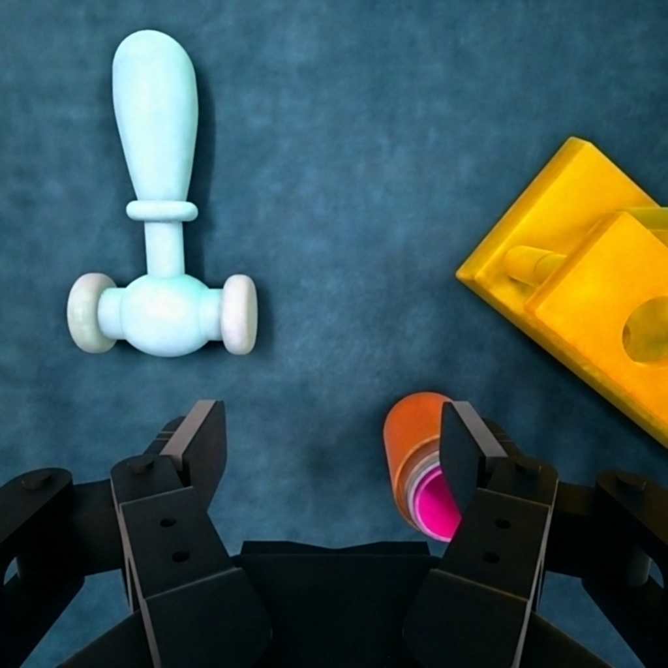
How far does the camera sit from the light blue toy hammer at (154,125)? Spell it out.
nineteen centimetres
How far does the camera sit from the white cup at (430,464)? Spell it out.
nineteen centimetres
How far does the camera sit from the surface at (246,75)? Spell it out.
twenty-one centimetres
